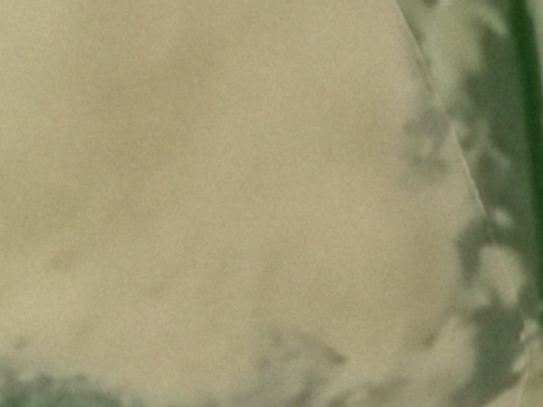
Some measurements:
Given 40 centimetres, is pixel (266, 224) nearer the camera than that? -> Yep
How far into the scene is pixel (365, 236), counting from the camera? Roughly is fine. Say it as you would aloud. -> Twenty-four centimetres
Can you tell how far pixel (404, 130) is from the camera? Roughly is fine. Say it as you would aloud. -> Twenty-four centimetres
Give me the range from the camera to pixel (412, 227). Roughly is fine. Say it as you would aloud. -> Twenty-four centimetres
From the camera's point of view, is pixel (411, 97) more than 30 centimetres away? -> Nope
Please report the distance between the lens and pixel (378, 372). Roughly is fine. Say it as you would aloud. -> Twenty-four centimetres
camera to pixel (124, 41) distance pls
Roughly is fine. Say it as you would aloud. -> Twenty-three centimetres
